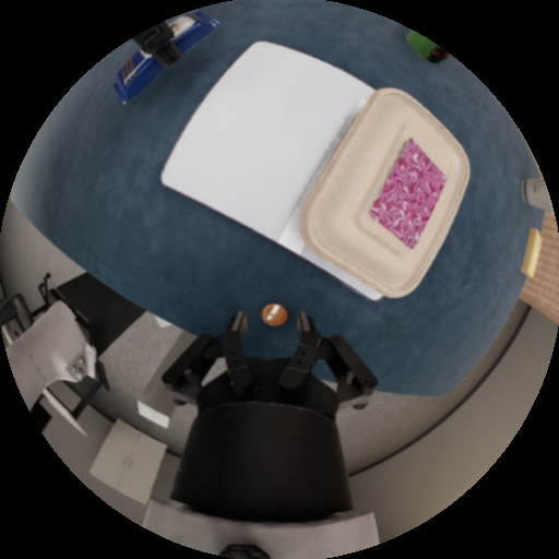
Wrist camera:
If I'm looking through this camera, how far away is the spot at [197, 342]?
136 millimeters.
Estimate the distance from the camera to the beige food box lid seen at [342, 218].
142 millimeters.
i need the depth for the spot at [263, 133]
156 millimeters.
